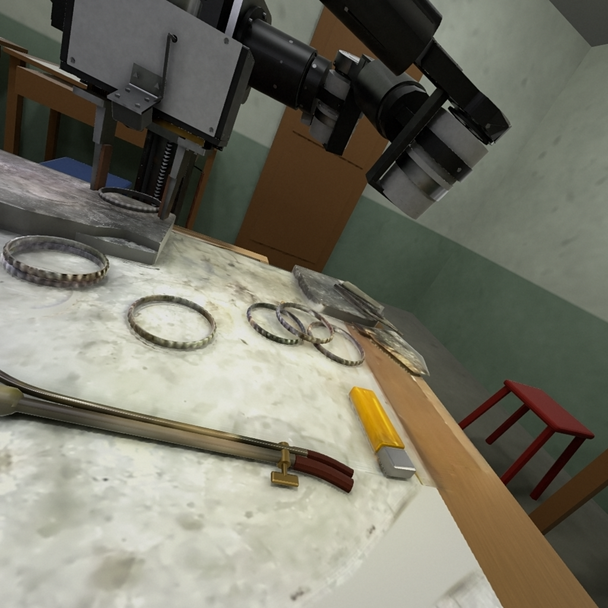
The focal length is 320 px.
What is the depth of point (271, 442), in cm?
17.8
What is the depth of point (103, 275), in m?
0.246
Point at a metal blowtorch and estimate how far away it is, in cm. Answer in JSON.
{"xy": [149, 428], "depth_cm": 15.3}
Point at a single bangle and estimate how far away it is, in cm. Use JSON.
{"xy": [155, 298], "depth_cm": 25.7}
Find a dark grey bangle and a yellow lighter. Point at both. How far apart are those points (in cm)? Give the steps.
Dark grey bangle: pixel (105, 190), depth ≈ 33.7 cm
Yellow lighter: pixel (401, 464), depth ≈ 20.5 cm
Gap in the image plane ≈ 35.4 cm
Depth gap = 33.7 - 20.5 = 13.2 cm
Distance = sqrt(gap in the image plane^2 + depth gap^2) = sqrt(35.4^2 + 13.2^2) = 37.8 cm
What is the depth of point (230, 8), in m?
0.635
